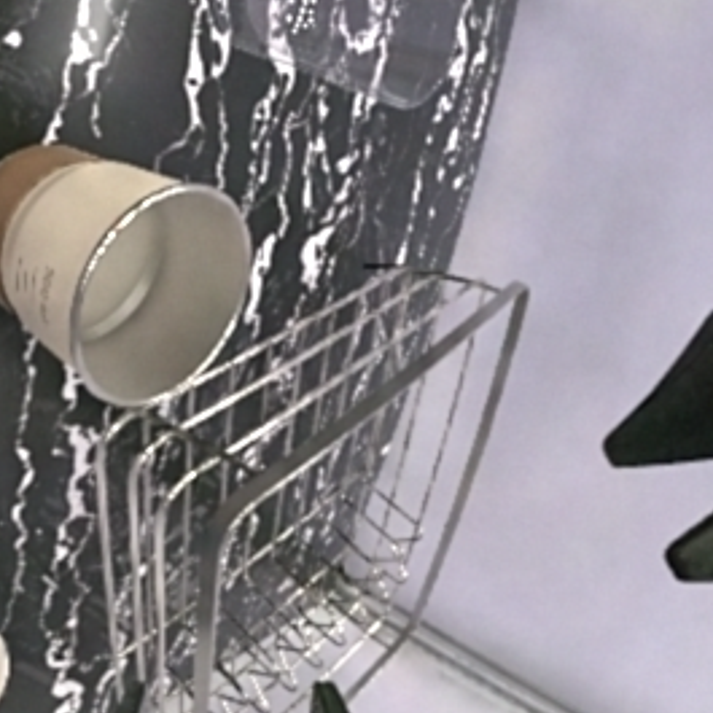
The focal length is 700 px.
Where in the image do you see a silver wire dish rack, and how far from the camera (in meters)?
(380,396), 0.331 meters

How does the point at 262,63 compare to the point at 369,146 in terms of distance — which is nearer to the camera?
the point at 262,63

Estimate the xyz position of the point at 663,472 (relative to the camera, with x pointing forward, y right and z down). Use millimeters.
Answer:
(648, 304, 120)

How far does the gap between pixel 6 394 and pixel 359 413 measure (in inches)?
6.21

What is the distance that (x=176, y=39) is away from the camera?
27.6cm

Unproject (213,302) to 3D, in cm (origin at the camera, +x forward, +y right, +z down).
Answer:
(25.7, -5.3, -2.0)

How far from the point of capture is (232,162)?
1.125 ft

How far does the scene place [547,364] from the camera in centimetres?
69.5

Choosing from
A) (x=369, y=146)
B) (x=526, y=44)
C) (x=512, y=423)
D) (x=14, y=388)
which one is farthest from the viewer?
(x=512, y=423)

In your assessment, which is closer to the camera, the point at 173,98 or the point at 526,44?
the point at 173,98

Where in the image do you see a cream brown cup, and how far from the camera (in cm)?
(100,240), 18.5 cm

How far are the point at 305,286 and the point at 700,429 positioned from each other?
0.265m

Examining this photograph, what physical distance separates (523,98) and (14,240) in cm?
57.9

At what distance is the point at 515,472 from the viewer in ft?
2.389

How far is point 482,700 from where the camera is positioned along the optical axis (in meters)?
0.750

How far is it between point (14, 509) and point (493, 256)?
529 millimetres

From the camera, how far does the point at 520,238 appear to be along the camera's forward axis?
689 millimetres

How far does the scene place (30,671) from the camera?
383mm

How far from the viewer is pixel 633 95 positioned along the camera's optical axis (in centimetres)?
60.6

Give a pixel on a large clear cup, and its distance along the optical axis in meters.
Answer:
(351, 17), 0.239 meters
